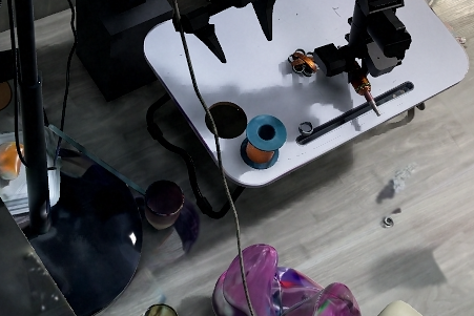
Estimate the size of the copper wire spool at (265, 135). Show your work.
True span ≈ 10.8 cm
Opposite edges: (254, 168), (272, 115)
Span in the image = √((272 − 254)² + (168 − 115)²) = 56 px
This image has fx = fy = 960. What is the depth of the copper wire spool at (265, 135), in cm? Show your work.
Depth = focal length × true span ÷ span in the image = 960 × 10.8 ÷ 56 = 185.1 cm
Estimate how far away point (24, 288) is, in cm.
162.7
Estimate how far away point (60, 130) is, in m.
1.877
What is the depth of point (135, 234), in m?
1.927
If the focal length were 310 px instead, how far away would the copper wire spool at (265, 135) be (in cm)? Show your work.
Depth = focal length × true span ÷ span in the image = 310 × 10.8 ÷ 56 = 59.8 cm
